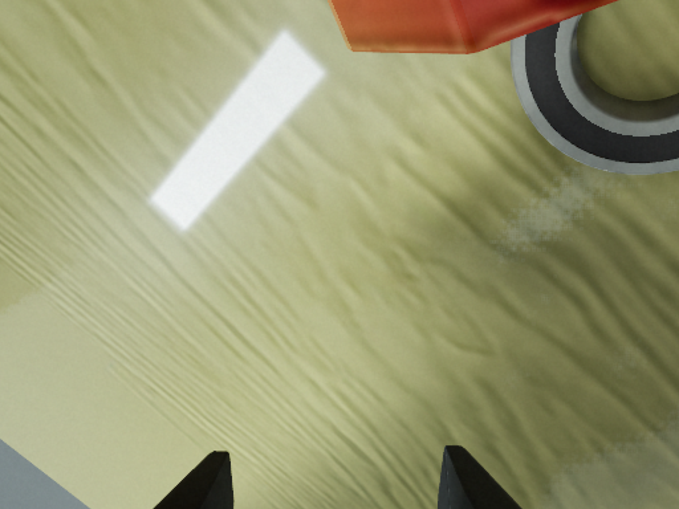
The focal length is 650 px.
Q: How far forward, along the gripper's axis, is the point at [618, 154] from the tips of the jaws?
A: roughly 5.7 centimetres
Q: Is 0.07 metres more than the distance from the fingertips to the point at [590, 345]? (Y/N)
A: N
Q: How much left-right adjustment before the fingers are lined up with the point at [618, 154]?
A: 6.1 centimetres to the right
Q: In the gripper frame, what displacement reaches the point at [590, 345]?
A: 7.2 centimetres to the right, 2.3 centimetres down, 7.6 centimetres forward
